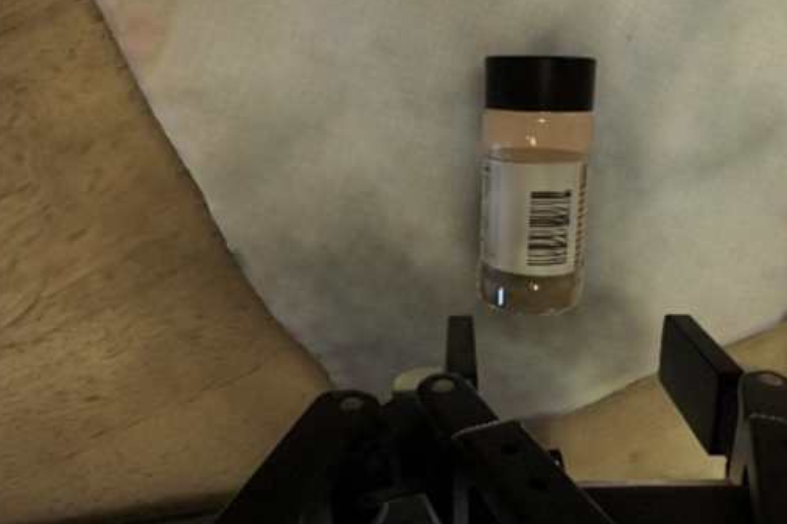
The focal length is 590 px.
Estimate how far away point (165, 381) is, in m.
0.298
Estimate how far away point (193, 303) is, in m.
0.285
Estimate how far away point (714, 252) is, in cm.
27.5
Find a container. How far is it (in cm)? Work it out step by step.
Pixel: (521, 156)
Opposite edges: (532, 315), (538, 112)
Apparent span = √((538 - 532)² + (315 - 112)²) = 203 px
True span ≈ 8.0 cm
Depth = focal length · true span / apparent span = 590 · 8.0 / 203 = 23.3 cm
